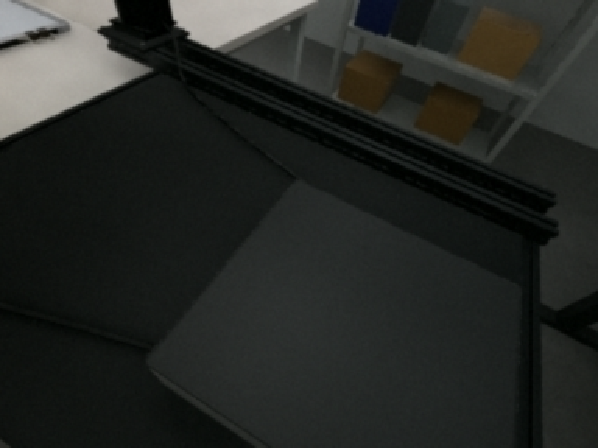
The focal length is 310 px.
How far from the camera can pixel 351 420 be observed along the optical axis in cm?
21.1

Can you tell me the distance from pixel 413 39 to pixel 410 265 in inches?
64.02

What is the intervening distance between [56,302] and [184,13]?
88.4 cm

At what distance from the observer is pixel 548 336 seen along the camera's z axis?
123.0cm

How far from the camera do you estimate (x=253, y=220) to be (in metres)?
0.396

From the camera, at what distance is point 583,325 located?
3.873 feet

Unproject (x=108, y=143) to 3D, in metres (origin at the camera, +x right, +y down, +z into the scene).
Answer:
(-0.271, -0.114, 0.444)

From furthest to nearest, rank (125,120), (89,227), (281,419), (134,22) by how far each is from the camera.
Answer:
(134,22)
(125,120)
(89,227)
(281,419)

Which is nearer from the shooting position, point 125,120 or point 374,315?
point 374,315

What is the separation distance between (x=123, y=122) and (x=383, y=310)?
46.5 cm

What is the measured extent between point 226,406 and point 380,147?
42.0 cm

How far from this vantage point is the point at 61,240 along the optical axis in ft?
1.120

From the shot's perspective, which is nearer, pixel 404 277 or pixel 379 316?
pixel 379 316

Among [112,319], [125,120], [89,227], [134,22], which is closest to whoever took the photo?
[112,319]

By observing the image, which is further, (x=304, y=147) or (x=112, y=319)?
(x=304, y=147)

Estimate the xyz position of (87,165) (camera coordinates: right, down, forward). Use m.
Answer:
(-0.279, -0.077, 0.413)

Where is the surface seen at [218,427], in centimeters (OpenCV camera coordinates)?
(-6.6, 16.9, 25.7)

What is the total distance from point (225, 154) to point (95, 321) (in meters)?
0.272

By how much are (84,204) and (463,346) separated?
43.1cm

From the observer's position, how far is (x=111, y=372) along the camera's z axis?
0.270m

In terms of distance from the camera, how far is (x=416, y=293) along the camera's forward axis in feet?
0.924

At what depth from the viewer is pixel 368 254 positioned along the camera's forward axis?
0.301 m

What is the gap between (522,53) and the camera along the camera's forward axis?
1373 mm
